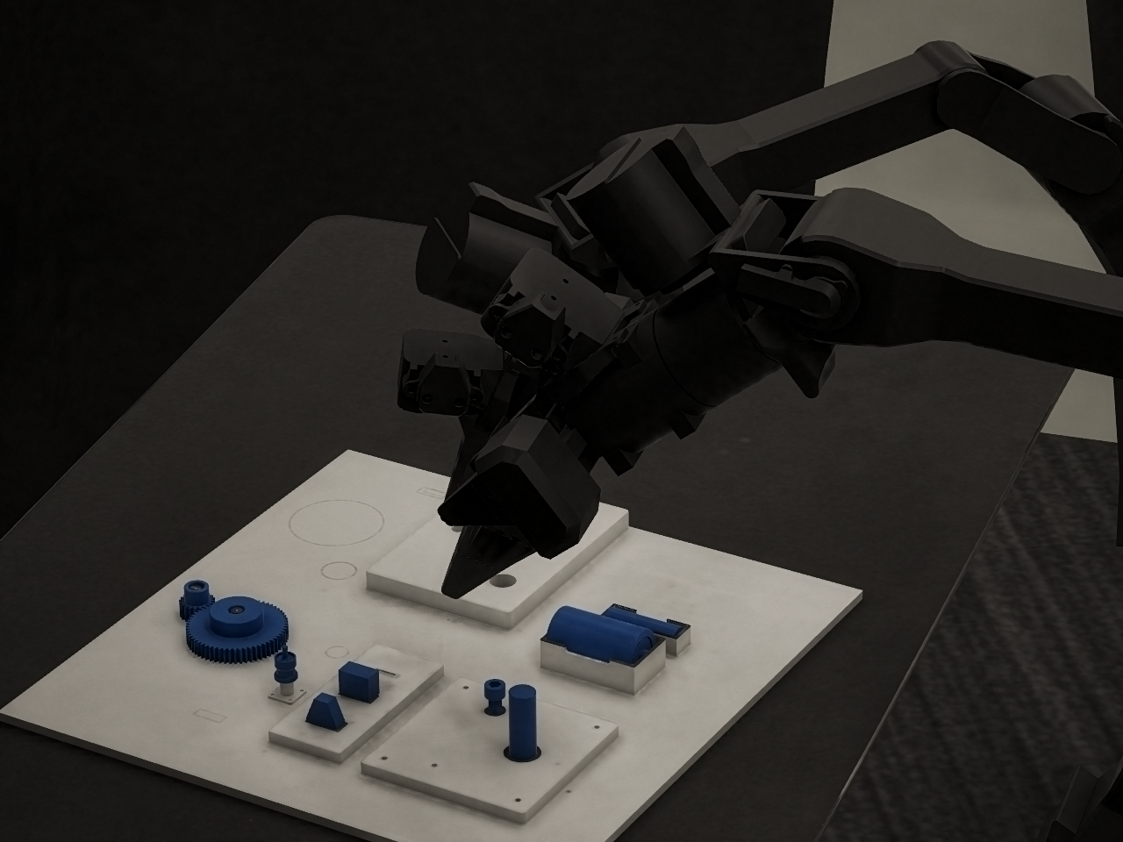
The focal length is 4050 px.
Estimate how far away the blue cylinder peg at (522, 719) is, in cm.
239.8
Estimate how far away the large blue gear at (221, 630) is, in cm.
247.7
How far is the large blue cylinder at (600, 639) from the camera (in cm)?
257.7
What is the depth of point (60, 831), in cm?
231.0
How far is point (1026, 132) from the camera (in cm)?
228.2
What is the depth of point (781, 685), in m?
2.444
